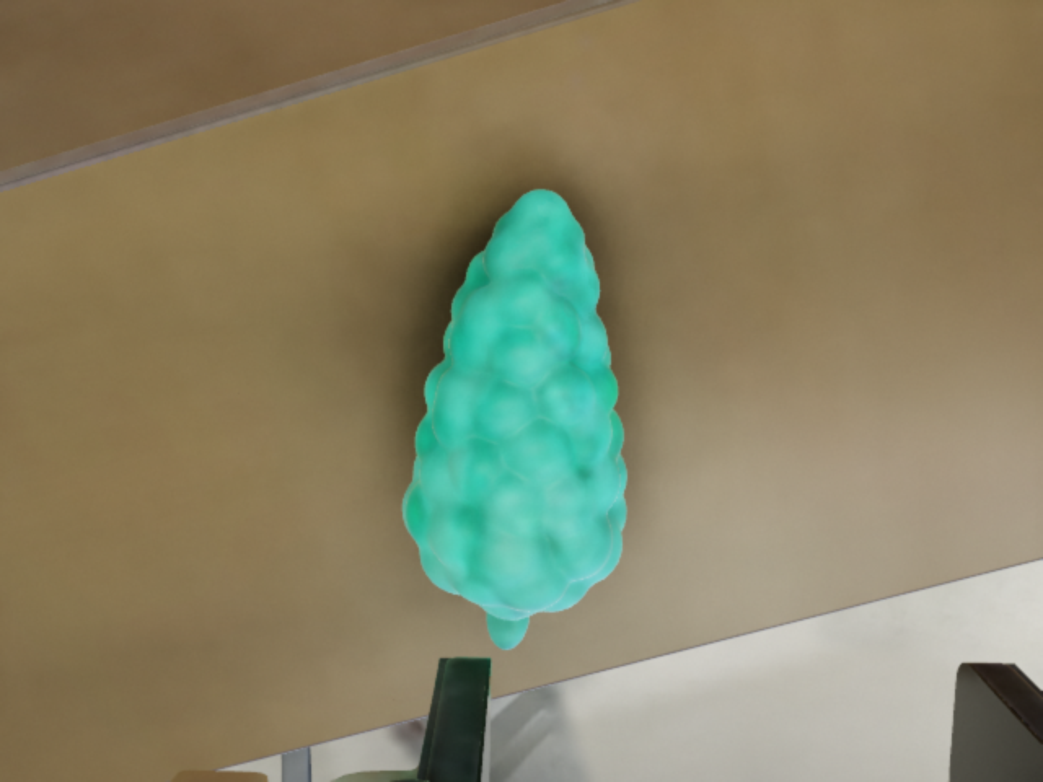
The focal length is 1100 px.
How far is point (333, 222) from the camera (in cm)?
20.8
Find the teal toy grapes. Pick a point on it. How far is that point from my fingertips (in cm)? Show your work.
Where the fingertips would meet: pixel (713, 699), depth ≈ 16.4 cm
Teal toy grapes: pixel (536, 391), depth ≈ 19.3 cm
Forward = object depth − fingertip depth = 19.3 − 16.4 = 2.9 cm
Right of the fingertips ≈ -2.6 cm
Down from the fingertips ≈ -4.6 cm
Total distance = √(forward² + right² + down²) = √(2.9² + (-2.6)² + (-4.6)²) = 6.0 cm
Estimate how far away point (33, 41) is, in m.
0.315
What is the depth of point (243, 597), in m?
0.247
